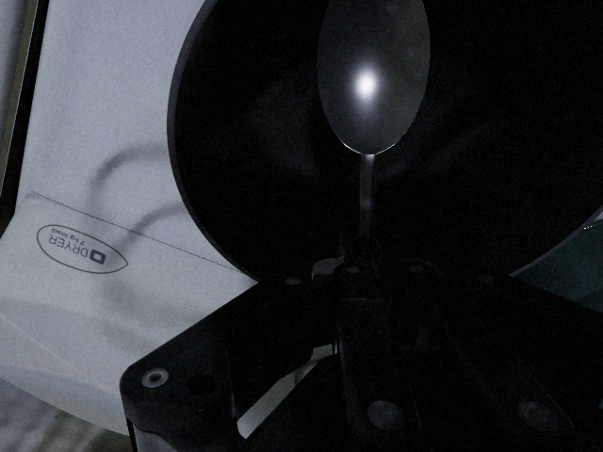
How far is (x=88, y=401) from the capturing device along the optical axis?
12.22 inches

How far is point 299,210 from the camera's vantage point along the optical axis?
268mm

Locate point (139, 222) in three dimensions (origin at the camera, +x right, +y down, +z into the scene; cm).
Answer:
(-13.3, -0.3, 33.2)

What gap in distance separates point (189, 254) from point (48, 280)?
10.8 cm

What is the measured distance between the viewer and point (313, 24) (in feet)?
0.76

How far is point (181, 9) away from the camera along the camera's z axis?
0.23 m

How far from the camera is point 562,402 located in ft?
0.27

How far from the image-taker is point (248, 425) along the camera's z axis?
0.34 m

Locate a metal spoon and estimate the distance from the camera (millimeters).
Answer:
[362,42], 141 millimeters

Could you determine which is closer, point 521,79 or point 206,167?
point 206,167

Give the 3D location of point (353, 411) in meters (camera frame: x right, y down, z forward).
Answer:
(0.009, 0.031, 0.070)

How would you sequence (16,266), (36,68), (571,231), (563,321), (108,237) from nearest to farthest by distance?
1. (563,321)
2. (571,231)
3. (36,68)
4. (16,266)
5. (108,237)

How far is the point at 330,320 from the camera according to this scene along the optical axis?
120mm

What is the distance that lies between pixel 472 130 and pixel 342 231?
0.535 ft

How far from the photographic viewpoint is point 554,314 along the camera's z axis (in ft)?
0.34

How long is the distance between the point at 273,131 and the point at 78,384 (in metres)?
0.23

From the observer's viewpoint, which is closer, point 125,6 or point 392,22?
point 392,22
